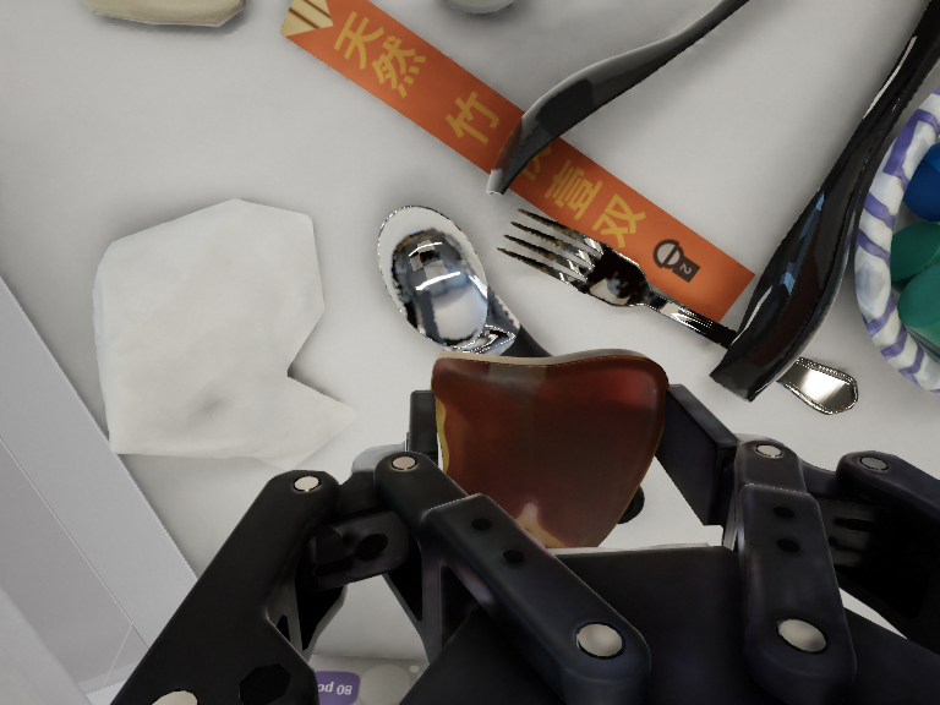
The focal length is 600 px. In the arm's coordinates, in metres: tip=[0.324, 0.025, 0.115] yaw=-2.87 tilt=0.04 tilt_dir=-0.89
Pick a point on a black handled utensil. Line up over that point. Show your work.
Black handled utensil: pixel (468, 318)
Where the gripper would land: (510, 333)
Error right in the picture ≈ -0.017 m
Error up in the picture ≈ 0.005 m
Picture right, in the arm's axes = (cos(yaw), sin(yaw)) = (cos(-2.87), sin(-2.87)) = (-0.963, -0.268)
Picture up, in the arm's axes = (-sin(yaw), cos(yaw)) = (0.268, -0.963)
Move = error right × picture right + error up × picture up = -0.017 × (-0.963, -0.268) + 0.005 × (0.268, -0.963) = (0.018, 0.000) m
New position = tip + move = (0.324, 0.025) + (0.018, 0.000) = (0.342, 0.025) m
Distance to move = √(0.018² + 0.000²) = 0.018 m
Lined up to begin with (within 0.02 m)? 0.018 < 0.02, so yes
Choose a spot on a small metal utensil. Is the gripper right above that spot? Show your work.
Small metal utensil: pixel (611, 288)
Where the gripper would land: (510, 333)
Error right in the picture ≈ 0.048 m
Error up in the picture ≈ 0.015 m
Picture right, in the arm's axes = (cos(yaw), sin(yaw)) = (cos(-2.87), sin(-2.87)) = (-0.963, -0.268)
Picture up, in the arm's axes = (-sin(yaw), cos(yaw)) = (0.268, -0.963)
Move = error right × picture right + error up × picture up = 0.048 × (-0.963, -0.268) + 0.015 × (0.268, -0.963) = (-0.042, -0.027) m
New position = tip + move = (0.324, 0.025) + (-0.042, -0.027) = (0.282, -0.002) m
Distance to move = √((-0.042)² + (-0.027)²) = 0.050 m
Lined up (within 0.02 m)? 0.050 ≥ 0.02, so no
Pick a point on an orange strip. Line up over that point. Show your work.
Orange strip: pixel (355, 50)
Where the gripper would land: (510, 333)
Error right in the picture ≈ -0.061 m
Error up in the picture ≈ 0.110 m
Picture right, in the arm's axes = (cos(yaw), sin(yaw)) = (cos(-2.87), sin(-2.87)) = (-0.963, -0.268)
Picture up, in the arm's axes = (-sin(yaw), cos(yaw)) = (0.268, -0.963)
Move = error right × picture right + error up × picture up = -0.061 × (-0.963, -0.268) + 0.110 × (0.268, -0.963) = (0.088, -0.090) m
New position = tip + move = (0.324, 0.025) + (0.088, -0.090) = (0.412, -0.065) m
Distance to move = √(0.088² + (-0.090)²) = 0.126 m
Lined up to begin with (within 0.02 m)? 0.126 ≥ 0.02, so no
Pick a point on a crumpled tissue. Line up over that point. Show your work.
Crumpled tissue: pixel (159, 339)
Where the gripper would land: (510, 333)
Error right in the picture ≈ -0.131 m
Error up in the picture ≈ 0.007 m
Picture right, in the arm's axes = (cos(yaw), sin(yaw)) = (cos(-2.87), sin(-2.87)) = (-0.963, -0.268)
Picture up, in the arm's axes = (-sin(yaw), cos(yaw)) = (0.268, -0.963)
Move = error right × picture right + error up × picture up = -0.131 × (-0.963, -0.268) + 0.007 × (0.268, -0.963) = (0.128, 0.028) m
New position = tip + move = (0.324, 0.025) + (0.128, 0.028) = (0.452, 0.053) m
Distance to move = √(0.128² + 0.028²) = 0.131 m
Lined up to begin with (within 0.02 m)? 0.131 ≥ 0.02, so no
